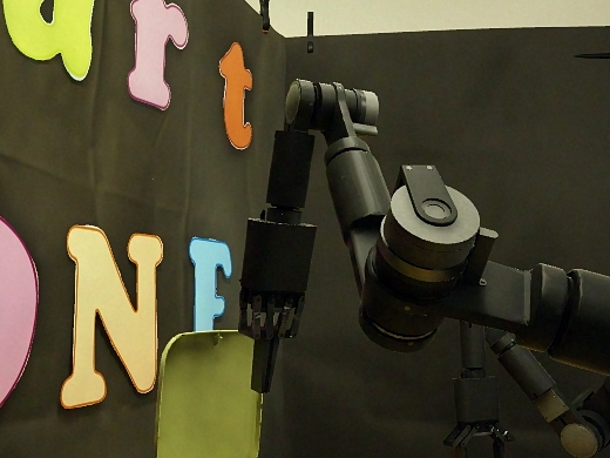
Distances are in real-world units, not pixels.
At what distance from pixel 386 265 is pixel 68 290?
28.56 inches

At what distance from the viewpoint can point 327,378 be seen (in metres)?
2.198

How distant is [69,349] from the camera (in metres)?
1.265

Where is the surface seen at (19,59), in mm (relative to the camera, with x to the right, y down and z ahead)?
(-420, -249, 1175)

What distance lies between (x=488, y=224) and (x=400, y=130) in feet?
1.139

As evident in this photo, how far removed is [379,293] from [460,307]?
0.223ft

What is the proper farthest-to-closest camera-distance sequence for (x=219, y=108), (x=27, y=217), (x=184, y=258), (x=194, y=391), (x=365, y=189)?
(x=219, y=108)
(x=184, y=258)
(x=27, y=217)
(x=194, y=391)
(x=365, y=189)

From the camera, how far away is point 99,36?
1.387 meters

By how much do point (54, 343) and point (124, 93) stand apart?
506 mm

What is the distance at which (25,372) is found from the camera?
115.1 cm

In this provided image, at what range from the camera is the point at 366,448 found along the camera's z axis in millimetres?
2151

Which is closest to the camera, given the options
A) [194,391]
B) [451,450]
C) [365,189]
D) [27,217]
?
[365,189]

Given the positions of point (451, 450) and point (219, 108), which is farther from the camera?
point (451, 450)

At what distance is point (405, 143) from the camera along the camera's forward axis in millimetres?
2228

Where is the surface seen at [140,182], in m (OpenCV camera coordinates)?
(-0.310, -0.087, 1.514)

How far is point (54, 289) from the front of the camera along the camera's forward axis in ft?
3.981

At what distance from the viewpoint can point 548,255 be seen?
2.177 metres

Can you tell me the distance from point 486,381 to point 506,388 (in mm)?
613

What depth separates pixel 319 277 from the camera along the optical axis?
2.213 metres

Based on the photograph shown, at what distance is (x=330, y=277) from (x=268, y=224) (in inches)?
50.67

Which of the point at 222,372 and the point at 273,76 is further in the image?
the point at 273,76

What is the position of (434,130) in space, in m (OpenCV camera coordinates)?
(0.354, -0.268, 2.226)

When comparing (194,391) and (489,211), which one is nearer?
(194,391)
